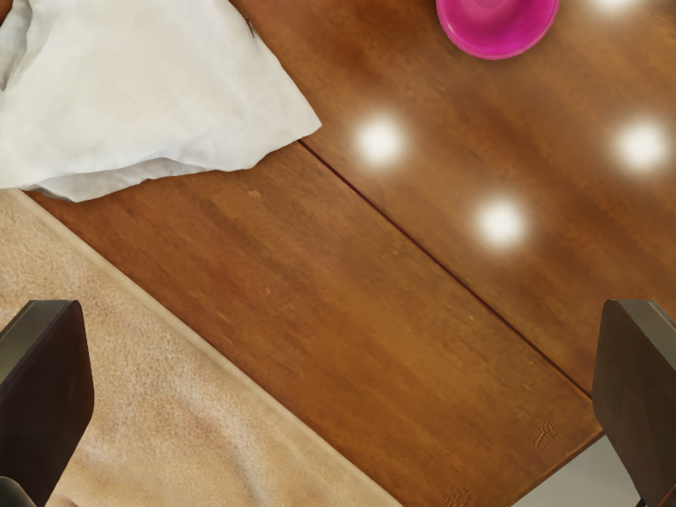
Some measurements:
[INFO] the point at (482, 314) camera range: 49 centimeters
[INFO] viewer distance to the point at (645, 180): 45 centimeters
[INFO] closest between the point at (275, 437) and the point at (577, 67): the point at (577, 67)
